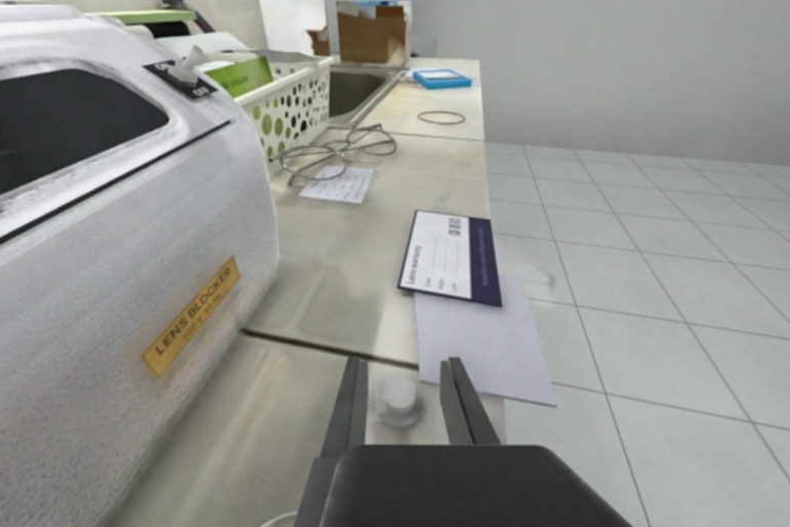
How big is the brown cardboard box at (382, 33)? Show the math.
Physical span ≈ 17.9 cm
Edge pixels: (337, 33), (411, 33)
Span in the image = 411 - 337 = 74 px
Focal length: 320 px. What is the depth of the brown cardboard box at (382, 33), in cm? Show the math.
Depth = focal length × physical span / span in the image = 320 × 17.9 / 74 = 77.4 cm
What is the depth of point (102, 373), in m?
0.082
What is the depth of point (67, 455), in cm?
7.6
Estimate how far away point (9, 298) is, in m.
0.064
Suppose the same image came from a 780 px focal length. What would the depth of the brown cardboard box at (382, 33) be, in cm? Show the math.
Depth = focal length × physical span / span in the image = 780 × 17.9 / 74 = 188.7 cm
